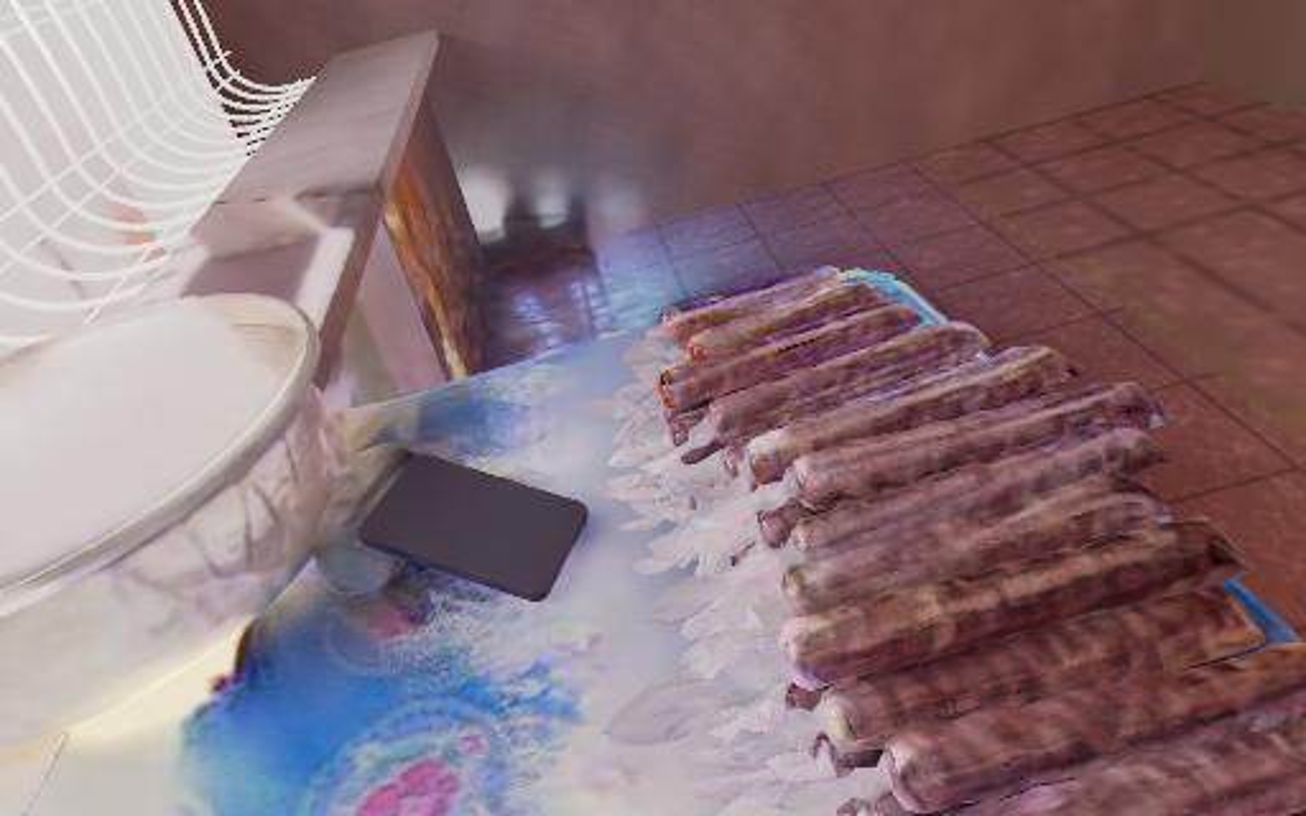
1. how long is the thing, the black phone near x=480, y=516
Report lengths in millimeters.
115
